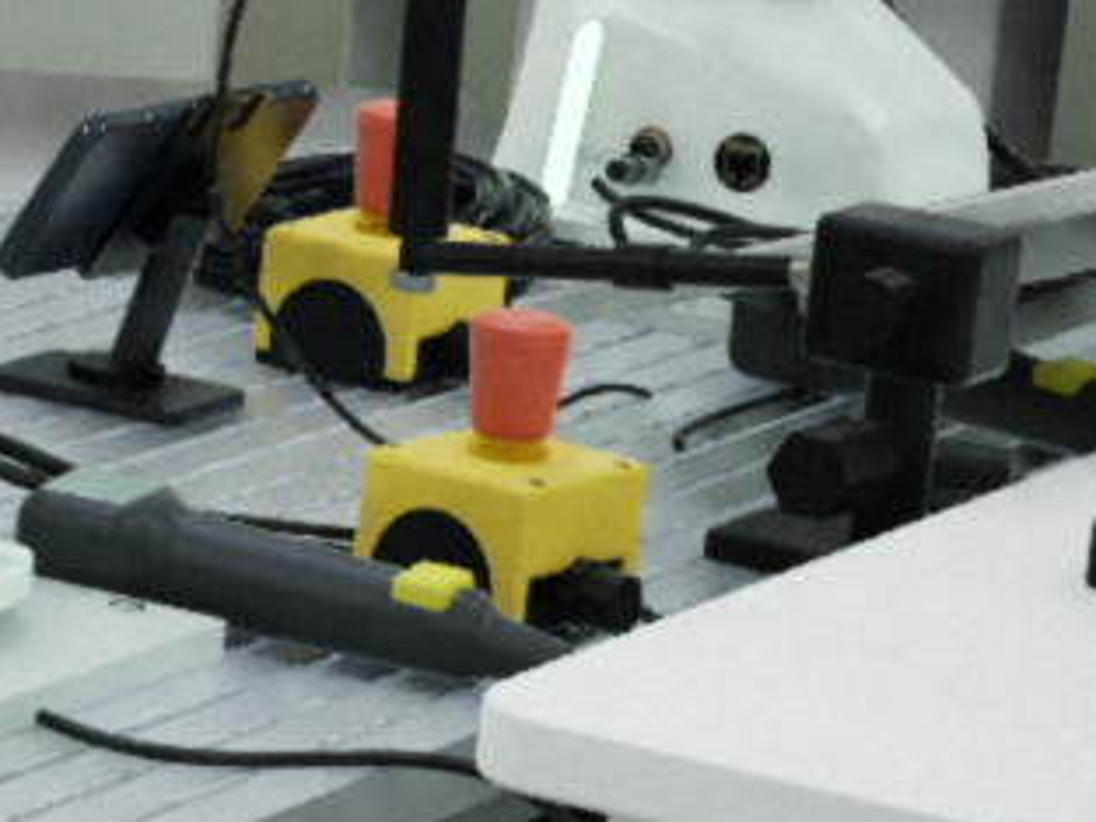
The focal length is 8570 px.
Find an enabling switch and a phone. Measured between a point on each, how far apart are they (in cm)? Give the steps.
Enabling switch: at (222, 571), depth ≈ 277.3 cm
Phone: at (85, 190), depth ≈ 304.6 cm
Gap across the image ≈ 14.1 cm
Depth gap = 304.6 - 277.3 = 27.3 cm
Distance = √(gap across the image² + depth gap²) = √(14.1² + 27.3²) = 30.7 cm
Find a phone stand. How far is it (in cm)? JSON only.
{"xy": [166, 229], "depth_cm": 308.5}
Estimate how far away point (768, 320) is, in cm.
323.2
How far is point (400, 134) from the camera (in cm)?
302.9
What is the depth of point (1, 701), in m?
2.633
